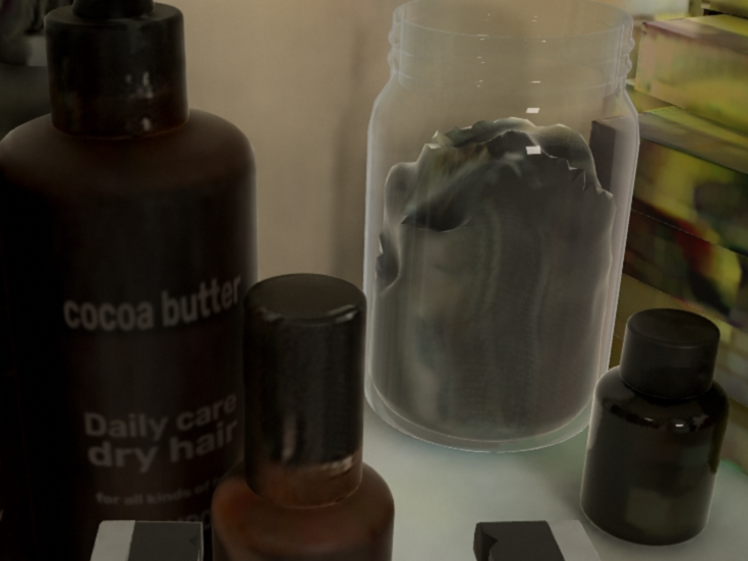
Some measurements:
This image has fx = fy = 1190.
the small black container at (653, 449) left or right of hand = right
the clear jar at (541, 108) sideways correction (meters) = 0.09 right
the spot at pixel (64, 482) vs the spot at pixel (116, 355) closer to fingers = spot at pixel (116, 355)
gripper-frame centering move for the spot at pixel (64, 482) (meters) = 0.06 left / 0.04 down
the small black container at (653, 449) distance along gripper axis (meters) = 0.21
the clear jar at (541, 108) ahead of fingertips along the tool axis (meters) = 0.27
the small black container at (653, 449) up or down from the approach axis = down
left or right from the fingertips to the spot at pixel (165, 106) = left
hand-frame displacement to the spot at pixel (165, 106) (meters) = 0.03 left / 0.05 up / 0.12 forward
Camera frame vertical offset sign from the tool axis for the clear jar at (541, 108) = up
